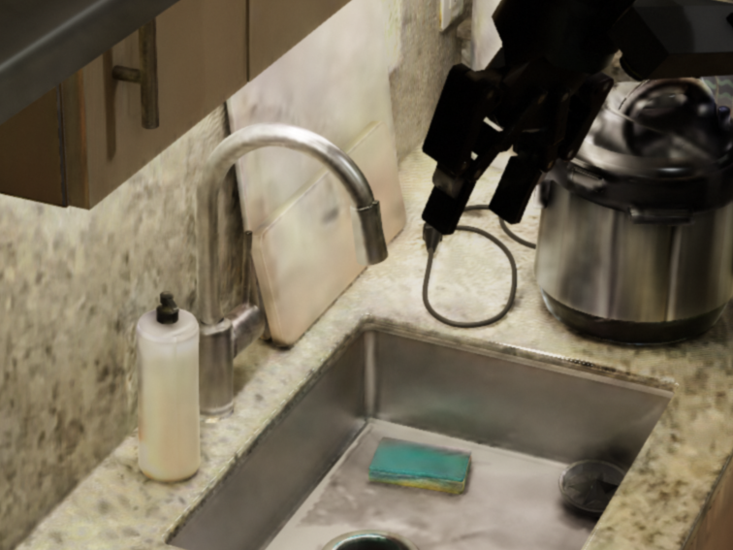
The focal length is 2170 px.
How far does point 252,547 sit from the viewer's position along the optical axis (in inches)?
94.75

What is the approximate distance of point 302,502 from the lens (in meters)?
2.499

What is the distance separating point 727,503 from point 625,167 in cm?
42.1

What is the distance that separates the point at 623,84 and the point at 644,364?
33.5 cm

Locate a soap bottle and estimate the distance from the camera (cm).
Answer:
(171, 429), 224.9 cm

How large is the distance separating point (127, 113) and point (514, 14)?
41.2 centimetres

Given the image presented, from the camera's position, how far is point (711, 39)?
3.941 ft

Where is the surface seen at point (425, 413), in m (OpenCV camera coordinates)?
(0.071, 0.168, 2.628)

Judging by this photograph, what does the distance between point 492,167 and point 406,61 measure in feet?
0.622

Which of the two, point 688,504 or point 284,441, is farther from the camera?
point 284,441

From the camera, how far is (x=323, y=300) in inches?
102.52

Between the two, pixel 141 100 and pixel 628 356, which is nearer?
pixel 141 100

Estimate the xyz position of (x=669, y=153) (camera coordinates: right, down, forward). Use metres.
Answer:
(0.344, -0.138, 2.469)

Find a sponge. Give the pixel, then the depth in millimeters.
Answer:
(400, 453), 2561 millimeters

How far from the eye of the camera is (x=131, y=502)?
7.382 ft

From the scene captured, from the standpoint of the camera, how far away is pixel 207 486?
7.482ft

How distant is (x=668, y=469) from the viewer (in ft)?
7.618

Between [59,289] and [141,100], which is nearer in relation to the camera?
[141,100]

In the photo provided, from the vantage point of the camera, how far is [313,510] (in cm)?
248.6
